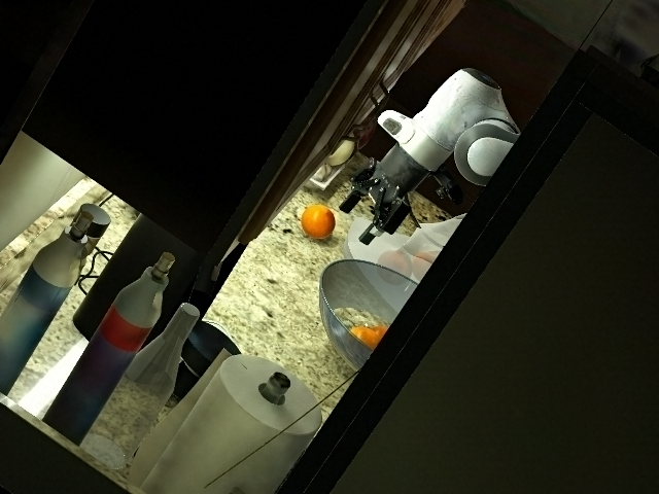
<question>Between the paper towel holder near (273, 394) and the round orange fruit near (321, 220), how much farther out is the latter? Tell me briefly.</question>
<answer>About 3.4 feet further away.</answer>
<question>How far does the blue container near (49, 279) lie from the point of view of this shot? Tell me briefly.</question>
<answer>Maybe 11.7 feet.</answer>
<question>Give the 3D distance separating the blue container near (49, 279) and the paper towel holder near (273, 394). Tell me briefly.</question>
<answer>~1.1 feet</answer>
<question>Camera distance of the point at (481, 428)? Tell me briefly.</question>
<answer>About 10.8 feet.</answer>
